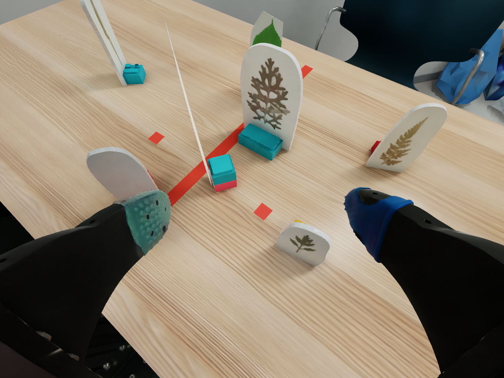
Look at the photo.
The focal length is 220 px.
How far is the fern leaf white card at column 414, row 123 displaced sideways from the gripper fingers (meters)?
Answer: 0.188 m right
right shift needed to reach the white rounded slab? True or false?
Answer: False
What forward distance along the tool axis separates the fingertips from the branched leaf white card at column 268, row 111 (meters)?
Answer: 0.222 m
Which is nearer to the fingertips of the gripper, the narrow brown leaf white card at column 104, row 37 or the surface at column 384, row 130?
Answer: The surface at column 384, row 130
